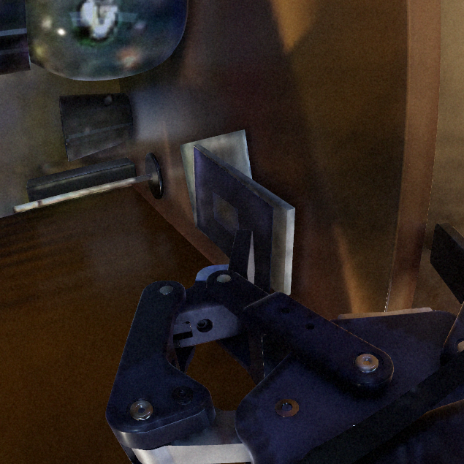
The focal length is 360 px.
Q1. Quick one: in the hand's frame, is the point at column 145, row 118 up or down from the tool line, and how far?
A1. The up/down offset of the point at column 145, row 118 from the tool axis, in the gripper's own frame, is 3.9cm up.

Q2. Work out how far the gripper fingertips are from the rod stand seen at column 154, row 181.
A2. The rod stand seen at column 154, row 181 sits 20.0cm from the gripper's fingertips.

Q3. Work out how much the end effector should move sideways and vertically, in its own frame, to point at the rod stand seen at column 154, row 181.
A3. In gripper coordinates, pointing the fingers straight at the rod stand seen at column 154, row 181 calls for a shift of 14.1cm left and 1.6cm down.

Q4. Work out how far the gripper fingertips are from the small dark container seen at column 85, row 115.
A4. The small dark container seen at column 85, row 115 sits 27.9cm from the gripper's fingertips.

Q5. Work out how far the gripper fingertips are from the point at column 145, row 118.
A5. The point at column 145, row 118 sits 22.8cm from the gripper's fingertips.

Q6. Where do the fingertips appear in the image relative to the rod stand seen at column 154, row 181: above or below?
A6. The fingertips appear below the rod stand seen at column 154, row 181 in the image.

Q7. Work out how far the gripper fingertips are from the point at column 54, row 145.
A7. The point at column 54, row 145 sits 34.9cm from the gripper's fingertips.

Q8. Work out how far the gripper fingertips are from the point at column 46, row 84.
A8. The point at column 46, row 84 sits 35.9cm from the gripper's fingertips.

